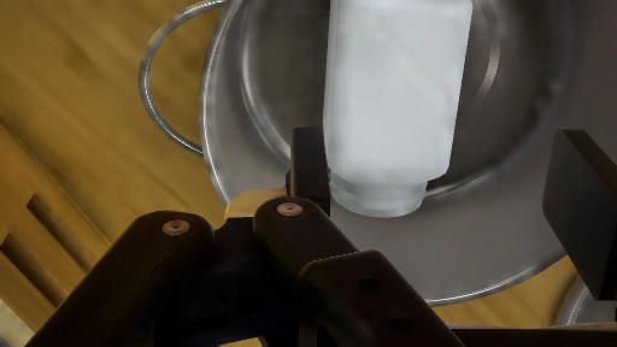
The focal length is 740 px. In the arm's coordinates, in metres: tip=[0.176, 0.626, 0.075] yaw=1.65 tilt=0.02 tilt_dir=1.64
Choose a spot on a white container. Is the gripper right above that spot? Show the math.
White container: at (400, 109)
Going straight down, the gripper lands at: (407, 99)
Error right in the image ≈ -0.002 m
Error up in the image ≈ -0.003 m
Image right, in the arm's axes = (cos(yaw), sin(yaw)) = (cos(1.65), sin(1.65)) = (-0.079, 0.997)
Image up, in the arm's axes = (-sin(yaw), cos(yaw)) = (-0.997, -0.079)
Move = error right × image right + error up × image up = -0.002 × (-0.079, 0.997) + (-0.003) × (-0.997, -0.079) = (0.003, -0.002) m
New position = tip + move = (0.176, 0.626) + (0.003, -0.002) = (0.179, 0.624) m
Length of the move = √(0.003² + (-0.002)²) = 0.004 m
Lined up (within 0.02 m)? 0.004 < 0.02, so yes
